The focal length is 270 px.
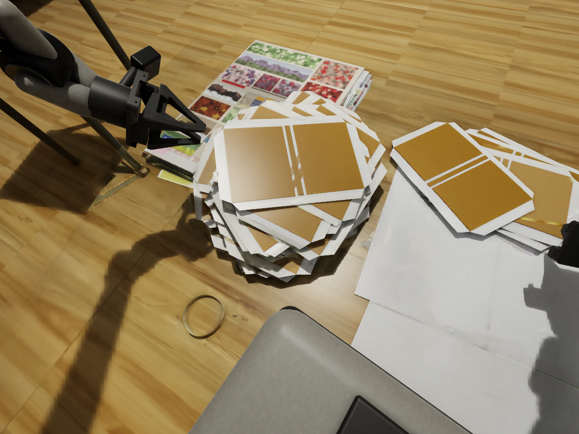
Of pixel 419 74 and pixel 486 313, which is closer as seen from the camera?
pixel 486 313

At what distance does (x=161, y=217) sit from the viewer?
25.82 inches

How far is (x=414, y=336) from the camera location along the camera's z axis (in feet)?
1.56

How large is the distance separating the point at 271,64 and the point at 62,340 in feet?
2.90

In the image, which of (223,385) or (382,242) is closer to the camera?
(223,385)

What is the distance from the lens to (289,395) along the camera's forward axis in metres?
0.30

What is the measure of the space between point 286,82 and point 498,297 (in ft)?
2.44

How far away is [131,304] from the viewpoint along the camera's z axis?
565 millimetres

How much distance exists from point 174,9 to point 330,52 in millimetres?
719

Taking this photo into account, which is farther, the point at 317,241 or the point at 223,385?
the point at 317,241

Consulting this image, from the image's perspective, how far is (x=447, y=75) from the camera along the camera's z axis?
767 mm

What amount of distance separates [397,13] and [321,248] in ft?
3.06

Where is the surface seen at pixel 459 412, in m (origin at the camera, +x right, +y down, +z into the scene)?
(0.270, 0.311, 0.420)

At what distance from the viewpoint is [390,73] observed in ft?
2.62

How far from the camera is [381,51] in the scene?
33.45 inches

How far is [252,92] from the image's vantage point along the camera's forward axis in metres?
0.80

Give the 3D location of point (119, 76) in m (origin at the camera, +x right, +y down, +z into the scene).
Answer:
(-0.590, -0.486, 0.944)
